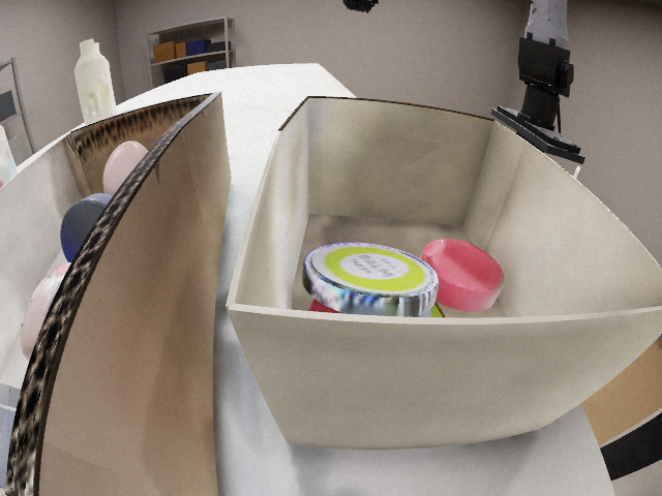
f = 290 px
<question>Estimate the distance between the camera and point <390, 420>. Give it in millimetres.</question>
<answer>44 millimeters.</answer>
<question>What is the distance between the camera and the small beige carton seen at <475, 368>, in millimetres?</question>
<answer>31 millimeters.</answer>
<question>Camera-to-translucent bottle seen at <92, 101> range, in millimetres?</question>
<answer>325 millimeters.</answer>
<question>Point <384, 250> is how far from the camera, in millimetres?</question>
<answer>99 millimeters.</answer>
